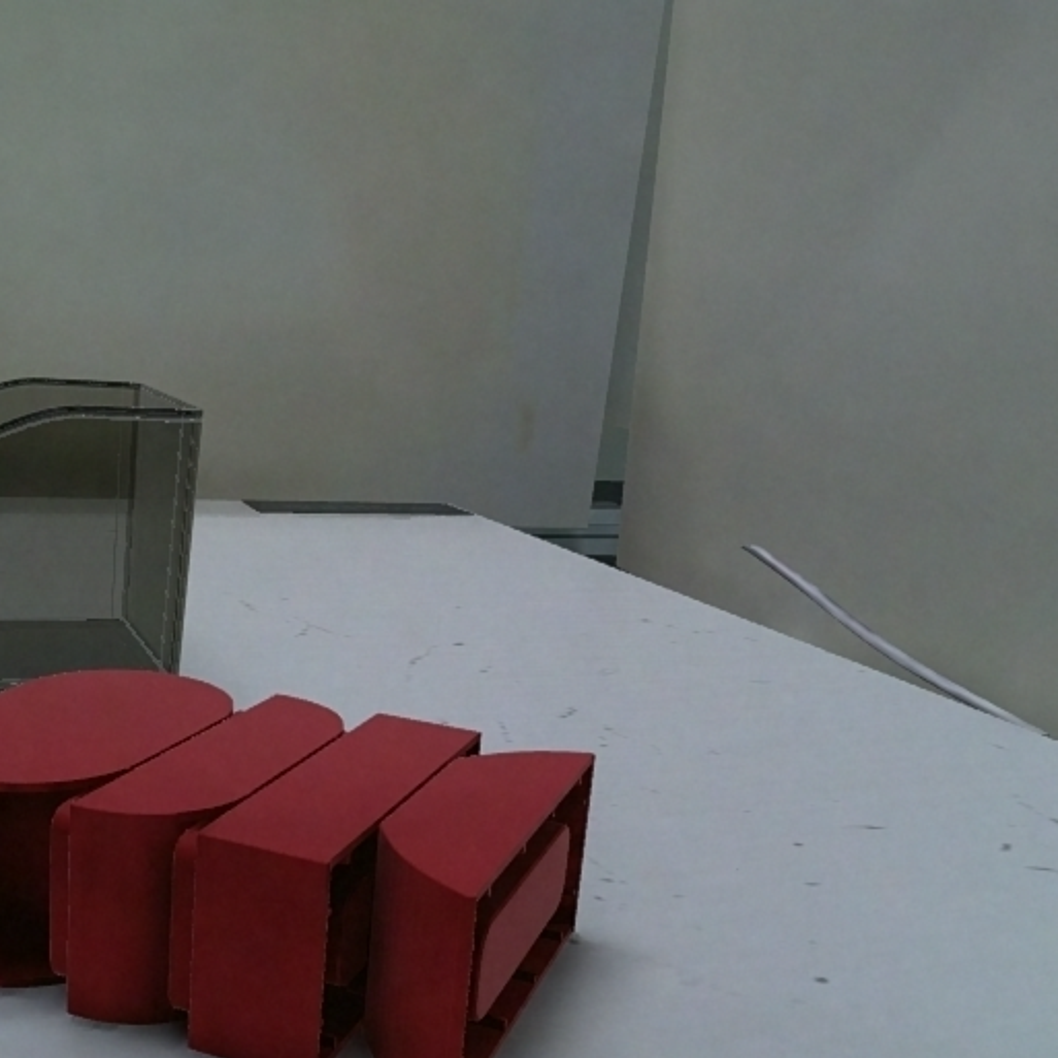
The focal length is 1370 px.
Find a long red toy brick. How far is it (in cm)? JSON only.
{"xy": [234, 920], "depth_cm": 18.0}
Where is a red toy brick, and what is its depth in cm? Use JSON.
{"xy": [137, 819], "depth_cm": 18.4}
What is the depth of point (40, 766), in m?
0.199
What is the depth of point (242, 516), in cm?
62.2
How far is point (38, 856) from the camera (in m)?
0.210
